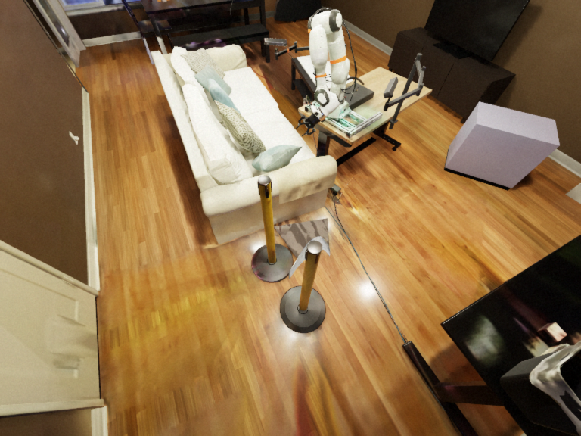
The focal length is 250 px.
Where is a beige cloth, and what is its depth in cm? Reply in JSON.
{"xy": [306, 178], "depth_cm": 183.1}
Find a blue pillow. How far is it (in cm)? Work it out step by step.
Pixel: (270, 162)
Opposite edges: (253, 166), (301, 148)
Apparent size = sqrt((301 - 253)^2 + (166 - 148)^2) = 51 px
Real size: about 38.9 cm
Distance from the camera = focal length * real size / apparent size = 250 * 38.9 / 51 = 190.7 cm
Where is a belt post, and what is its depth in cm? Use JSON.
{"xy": [309, 304], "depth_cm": 188.8}
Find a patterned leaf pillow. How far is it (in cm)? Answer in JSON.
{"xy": [242, 130], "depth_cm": 182.3}
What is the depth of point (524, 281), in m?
1.281
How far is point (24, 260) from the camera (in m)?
1.391
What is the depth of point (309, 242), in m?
1.072
